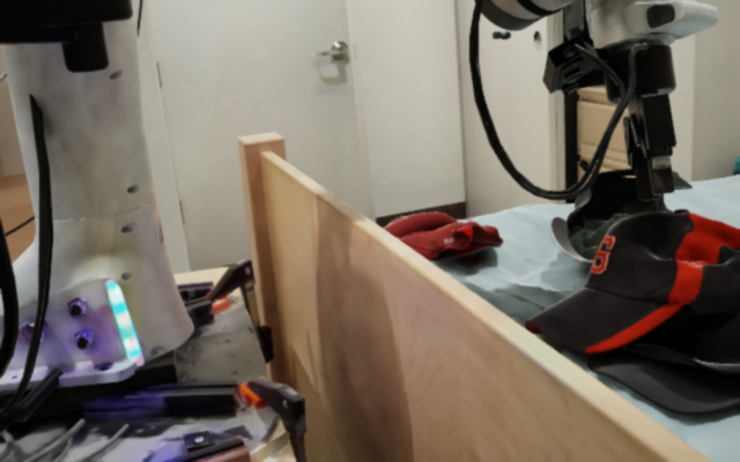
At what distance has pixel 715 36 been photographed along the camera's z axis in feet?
8.216

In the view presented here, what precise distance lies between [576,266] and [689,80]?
5.454 ft

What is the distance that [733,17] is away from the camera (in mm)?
2511

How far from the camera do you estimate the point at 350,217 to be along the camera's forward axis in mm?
803

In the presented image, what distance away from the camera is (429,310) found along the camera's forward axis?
0.630m

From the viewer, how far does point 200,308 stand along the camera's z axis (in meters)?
0.904

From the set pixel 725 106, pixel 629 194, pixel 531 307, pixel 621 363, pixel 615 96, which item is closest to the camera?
pixel 621 363

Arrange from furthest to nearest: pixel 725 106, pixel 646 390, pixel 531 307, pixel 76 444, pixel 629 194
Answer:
pixel 725 106, pixel 629 194, pixel 531 307, pixel 646 390, pixel 76 444

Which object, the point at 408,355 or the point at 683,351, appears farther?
the point at 683,351

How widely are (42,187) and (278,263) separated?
591 millimetres

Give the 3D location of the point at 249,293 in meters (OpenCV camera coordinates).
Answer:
(-0.154, 0.081, 1.009)

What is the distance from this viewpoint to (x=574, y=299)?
0.839 meters

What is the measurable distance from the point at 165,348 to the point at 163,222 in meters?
1.620

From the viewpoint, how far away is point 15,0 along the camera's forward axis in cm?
19.2

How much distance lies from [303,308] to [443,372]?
0.499m

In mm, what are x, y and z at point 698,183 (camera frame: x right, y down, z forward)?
(594, -87, 1426)

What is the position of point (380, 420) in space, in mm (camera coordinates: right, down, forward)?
(12, 200, 829)

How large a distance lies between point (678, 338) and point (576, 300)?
0.123 metres

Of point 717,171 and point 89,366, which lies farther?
point 717,171

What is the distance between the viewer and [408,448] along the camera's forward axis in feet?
2.472

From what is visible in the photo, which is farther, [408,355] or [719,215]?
[719,215]

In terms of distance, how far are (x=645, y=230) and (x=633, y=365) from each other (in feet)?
0.488

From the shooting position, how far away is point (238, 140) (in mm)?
1224
